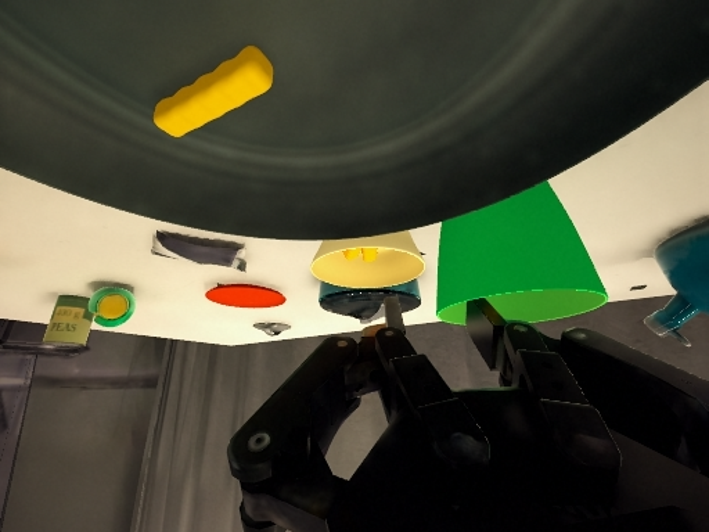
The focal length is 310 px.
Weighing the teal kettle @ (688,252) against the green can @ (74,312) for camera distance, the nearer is the teal kettle.
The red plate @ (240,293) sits 15.3in from the camera.
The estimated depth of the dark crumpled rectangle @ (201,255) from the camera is 10.9in.
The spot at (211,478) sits 56.3in from the camera.
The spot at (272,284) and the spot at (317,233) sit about 8.6in from each other.
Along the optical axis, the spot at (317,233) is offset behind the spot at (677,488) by 4.5in.
